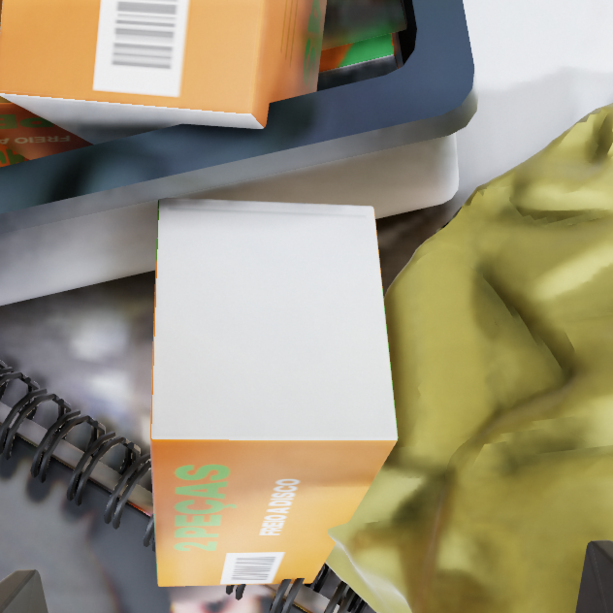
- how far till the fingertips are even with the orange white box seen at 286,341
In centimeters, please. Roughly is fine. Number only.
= 6
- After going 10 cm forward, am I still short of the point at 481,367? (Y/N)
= N
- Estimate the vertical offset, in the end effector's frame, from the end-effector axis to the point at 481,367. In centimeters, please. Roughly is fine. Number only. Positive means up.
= -1
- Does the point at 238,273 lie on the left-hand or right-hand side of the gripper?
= left
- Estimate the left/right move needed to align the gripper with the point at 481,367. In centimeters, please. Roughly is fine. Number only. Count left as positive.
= -4
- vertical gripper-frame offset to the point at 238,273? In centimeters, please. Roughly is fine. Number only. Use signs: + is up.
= +2
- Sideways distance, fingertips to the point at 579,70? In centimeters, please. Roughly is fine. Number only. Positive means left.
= -8
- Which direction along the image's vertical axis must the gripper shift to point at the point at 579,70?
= up
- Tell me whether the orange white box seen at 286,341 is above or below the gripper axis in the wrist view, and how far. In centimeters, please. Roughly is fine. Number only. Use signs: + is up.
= +1
